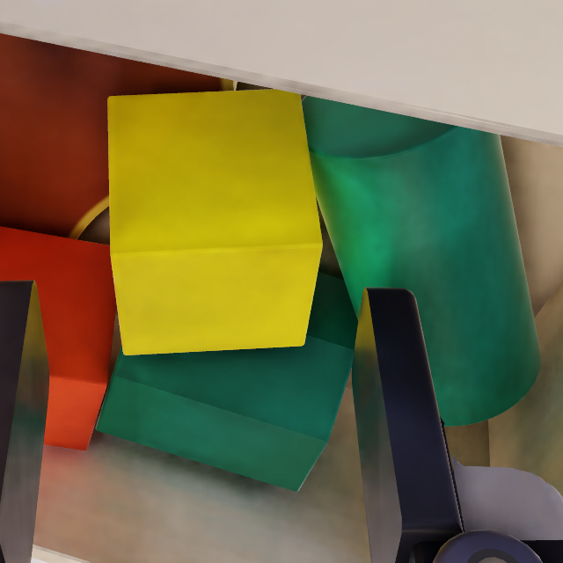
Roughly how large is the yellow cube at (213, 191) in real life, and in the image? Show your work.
True span ≈ 4.0 cm
Endpoints: (208, 91), (221, 350)
Apparent span = √((221 - 208)² + (350 - 91)²) = 259 px
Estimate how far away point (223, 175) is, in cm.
14.6
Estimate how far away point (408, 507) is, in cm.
10.8
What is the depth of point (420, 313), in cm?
16.1
